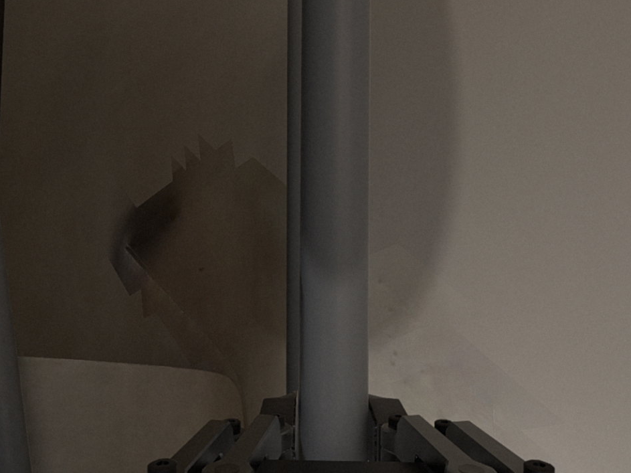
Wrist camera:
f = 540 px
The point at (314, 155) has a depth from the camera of 17.7 centimetres.
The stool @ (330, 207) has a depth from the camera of 17.4 centimetres.
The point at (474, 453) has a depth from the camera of 13.1 centimetres.
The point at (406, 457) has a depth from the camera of 14.4 centimetres.
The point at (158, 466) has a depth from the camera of 10.8 centimetres.
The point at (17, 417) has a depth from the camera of 36.5 centimetres.
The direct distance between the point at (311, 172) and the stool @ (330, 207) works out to 1.3 centimetres.
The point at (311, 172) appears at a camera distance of 17.8 centimetres.
